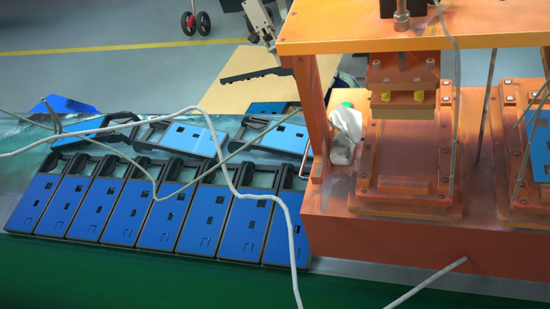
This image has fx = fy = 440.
I'd like to know the distance between the spot at pixel [470, 262] and the spot at pixel [33, 258].
a) 120 centimeters
b) 74 centimeters
b)
Need to know how much deeper the spot at pixel [369, 122] is than the spot at pixel [487, 31].
a) 9 centimeters
b) 15 centimeters
c) 24 centimeters
d) 5 centimeters
c)
Quick sanity check: the spot at pixel [33, 258] more than 190 centimeters out from the camera?
a) Yes
b) No
b)
Is the spot at pixel [78, 120] more remote from the camera than the spot at pixel [454, 99]?
a) Yes
b) No
a)
Looking at this photo, is the spot at pixel [205, 51] or the spot at pixel [470, 262] farther from where the picture was taken?
a) the spot at pixel [470, 262]
b) the spot at pixel [205, 51]
b)
How far is the spot at pixel [205, 51] located from the spot at pixel [369, 122]?
a) 208 centimeters
b) 335 centimeters
a)
Work out how far the spot at pixel [454, 99] is from the spot at pixel [78, 120].
a) 49 centimeters
b) 28 centimeters
c) 16 centimeters
d) 86 centimeters
d)
